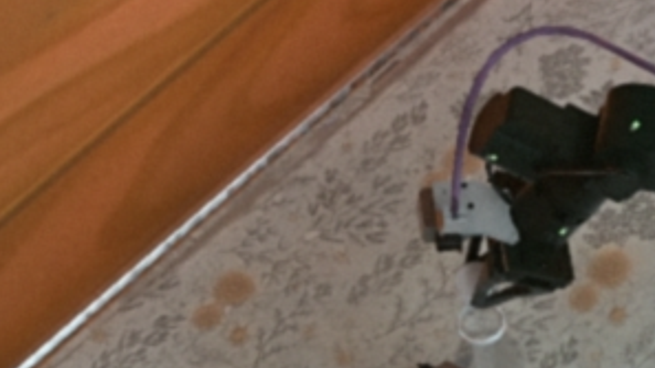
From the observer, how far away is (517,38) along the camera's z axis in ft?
9.597

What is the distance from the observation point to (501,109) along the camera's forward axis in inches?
113.09

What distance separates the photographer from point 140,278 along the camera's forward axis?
3.404 meters

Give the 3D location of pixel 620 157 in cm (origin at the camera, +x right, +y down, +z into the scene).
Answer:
(23.6, -2.1, 283.1)

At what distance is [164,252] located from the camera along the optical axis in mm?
3429

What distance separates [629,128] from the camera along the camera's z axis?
2832 mm

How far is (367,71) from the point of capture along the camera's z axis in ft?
11.547

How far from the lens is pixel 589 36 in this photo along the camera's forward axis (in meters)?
2.908

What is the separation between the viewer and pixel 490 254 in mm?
2962

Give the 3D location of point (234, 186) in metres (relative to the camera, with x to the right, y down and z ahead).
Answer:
(-0.091, 0.002, 3.461)

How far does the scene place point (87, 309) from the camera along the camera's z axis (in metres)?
3.392
